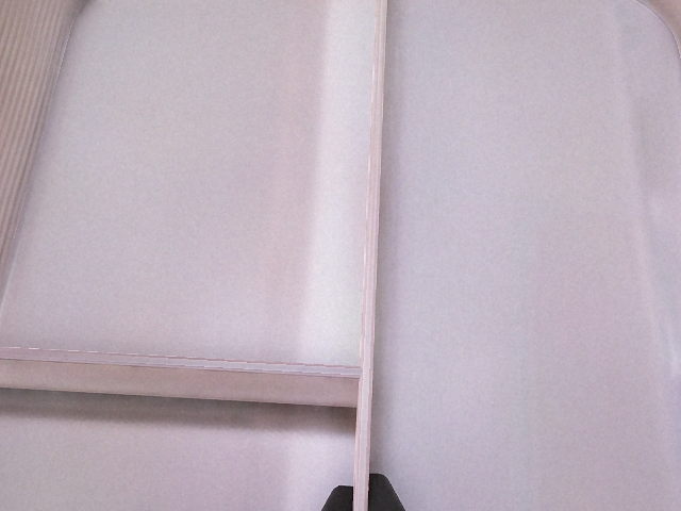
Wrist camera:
1. Roughly how far is the surface at (315,454) from the surface at (593,259) in the actual scene (m)?
0.068
2. When you look at this picture and think about how far things are from the camera, which would you say is nearer, the surface at (519,487) or the surface at (451,202)?
surface at (519,487)
3. Measure the surface at (519,487) to the surface at (186,210), straight line. (in m)
0.085
4. How far does the surface at (144,393) lie from the point of view of this shot (m)?
0.121
5. Estimate the true distance between the surface at (630,432) and the surface at (451,202). (in m)
0.056
6. Need depth of the surface at (315,454) from the camera. (in m)
0.119
7. Report the depth value at the surface at (593,259). (in m)
0.133
8. Given 0.09m, is the surface at (186,210) nearer the camera than that? True or false?
false
